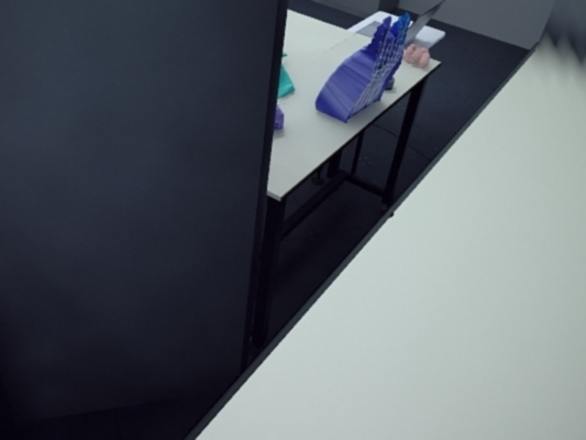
How much distance separates the camera from the large purple tissue package @ (340, 100)? In m, please. Digits only.
=> 1.93
How much distance separates the camera from the pink cloth @ (421, 54)? In m, please. Digits only.
=> 2.36
How much distance separates the camera from point (45, 349)? In m, please. Digits only.
=> 1.65
How much distance separates the camera from the laptop @ (424, 19)? In m, please. Digits only.
=> 2.85
How much distance separates the camera from point (225, 213)? In m, please. Digits only.
=> 1.50
How much distance separates the camera from point (266, 85)? In m, please. Digits only.
=> 1.29
How much distance separates the camera from point (2, 307)? In m, please. Digits only.
=> 1.50
